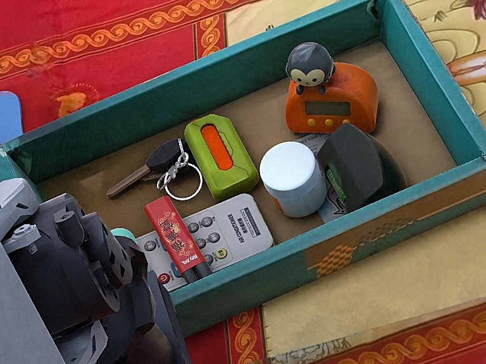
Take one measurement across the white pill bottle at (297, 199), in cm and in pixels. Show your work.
Real size ≈ 3.9 cm
Opposite edges: (277, 208), (326, 187)
Size in pixels = sqrt((326 - 277)^2 + (208 - 187)^2) = 53 px
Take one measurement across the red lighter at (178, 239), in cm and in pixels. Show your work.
Real size ≈ 2.1 cm
Opposite edges: (165, 247), (190, 233)
Size in pixels = sqrt((190 - 165)^2 + (247 - 233)^2) = 29 px
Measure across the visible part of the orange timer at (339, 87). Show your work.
Real size ≈ 6.7 cm
Opposite edges: (289, 87), (376, 87)
Size in pixels = 376 - 289 = 87 px
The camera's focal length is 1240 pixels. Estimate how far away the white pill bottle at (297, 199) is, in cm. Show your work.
Distance from the camera = focal length * real size / size in pixels = 1240 * 3.9 / 53 = 91.2 cm
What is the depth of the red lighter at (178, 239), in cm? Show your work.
Distance from the camera = focal length * real size / size in pixels = 1240 * 2.1 / 29 = 89.8 cm
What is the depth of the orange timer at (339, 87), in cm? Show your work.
Distance from the camera = focal length * real size / size in pixels = 1240 * 6.7 / 87 = 95.5 cm
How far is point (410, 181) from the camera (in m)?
0.926
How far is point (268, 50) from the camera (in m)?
0.963
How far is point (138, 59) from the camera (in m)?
1.034
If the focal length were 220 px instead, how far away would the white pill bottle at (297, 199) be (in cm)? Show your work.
Distance from the camera = focal length * real size / size in pixels = 220 * 3.9 / 53 = 16.2 cm
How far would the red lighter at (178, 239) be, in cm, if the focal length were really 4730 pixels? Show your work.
Distance from the camera = focal length * real size / size in pixels = 4730 * 2.1 / 29 = 342.5 cm
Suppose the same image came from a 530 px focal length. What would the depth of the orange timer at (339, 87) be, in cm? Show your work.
Distance from the camera = focal length * real size / size in pixels = 530 * 6.7 / 87 = 40.8 cm
